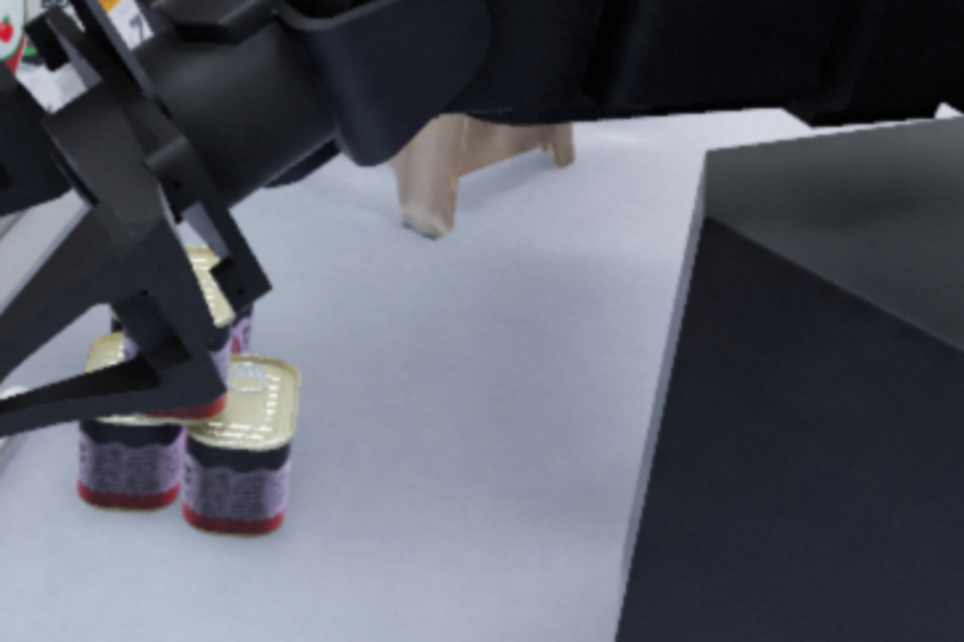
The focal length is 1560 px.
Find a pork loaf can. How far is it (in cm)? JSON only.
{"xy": [252, 458], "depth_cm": 78.7}
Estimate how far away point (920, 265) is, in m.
0.580
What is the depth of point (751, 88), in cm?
56.2
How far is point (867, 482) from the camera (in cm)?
55.5
